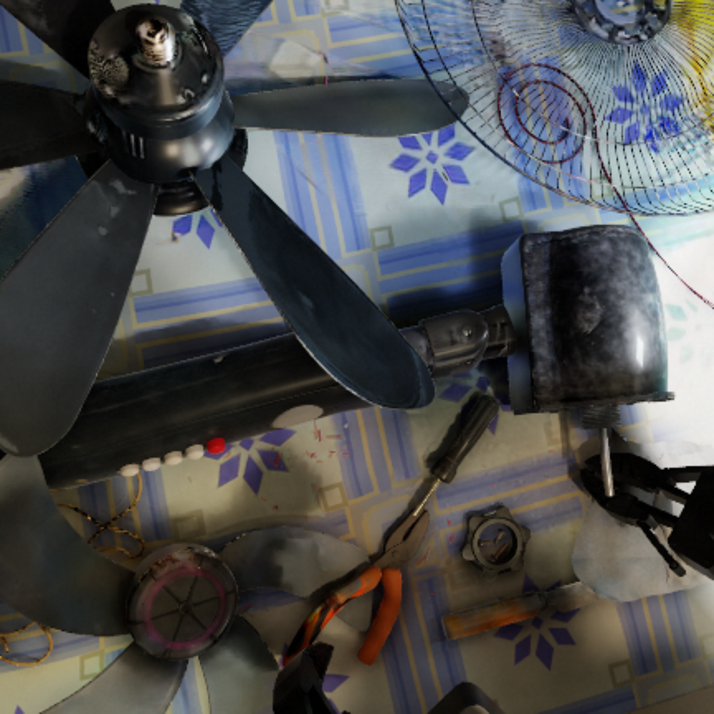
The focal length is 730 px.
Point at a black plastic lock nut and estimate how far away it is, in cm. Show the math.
Position in the image: (486, 566)
Edges: (468, 515), (522, 569)
Size in pixels = sqrt((522 - 468)^2 + (569 - 515)^2) = 76 px
Physical size: about 7.4 cm
Distance from the camera = focal length * physical size / size in pixels = 730 * 7.4 / 76 = 71.1 cm
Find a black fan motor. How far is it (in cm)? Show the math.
Position in the image: (610, 337)
Edges: (509, 372), (667, 351)
Size in pixels = sqrt((667 - 509)^2 + (372 - 351)^2) = 159 px
Physical size: about 14.0 cm
Distance from the camera = focal length * physical size / size in pixels = 730 * 14.0 / 159 = 64.3 cm
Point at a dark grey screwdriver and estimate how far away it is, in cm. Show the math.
Position in the image: (463, 440)
Edges: (414, 515), (492, 398)
Size in pixels = sqrt((492 - 414)^2 + (515 - 398)^2) = 141 px
Physical size: about 13.4 cm
Distance from the camera = focal length * physical size / size in pixels = 730 * 13.4 / 141 = 69.4 cm
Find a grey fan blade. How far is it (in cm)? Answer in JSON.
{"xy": [180, 592], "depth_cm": 62.5}
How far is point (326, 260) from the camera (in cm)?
62.5
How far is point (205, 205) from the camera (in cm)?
64.1
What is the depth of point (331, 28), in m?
0.730
